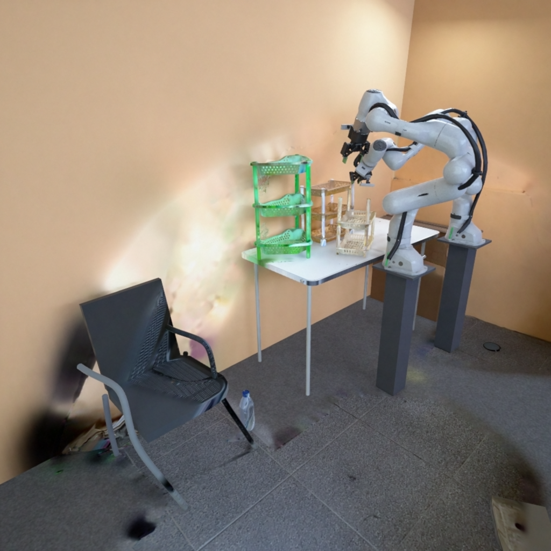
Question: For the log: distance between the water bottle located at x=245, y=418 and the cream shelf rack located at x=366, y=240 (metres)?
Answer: 1.12 m

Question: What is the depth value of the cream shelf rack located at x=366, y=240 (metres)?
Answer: 2.18 m

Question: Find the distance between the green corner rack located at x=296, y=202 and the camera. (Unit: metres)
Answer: 2.36 m

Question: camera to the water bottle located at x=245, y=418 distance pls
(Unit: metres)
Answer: 2.02 m

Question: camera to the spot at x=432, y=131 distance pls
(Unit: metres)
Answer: 1.64 m

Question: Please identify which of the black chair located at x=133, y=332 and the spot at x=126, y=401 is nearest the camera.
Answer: the spot at x=126, y=401

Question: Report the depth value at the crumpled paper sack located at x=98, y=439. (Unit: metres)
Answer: 1.96 m

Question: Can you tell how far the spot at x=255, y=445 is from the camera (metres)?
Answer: 1.94 m

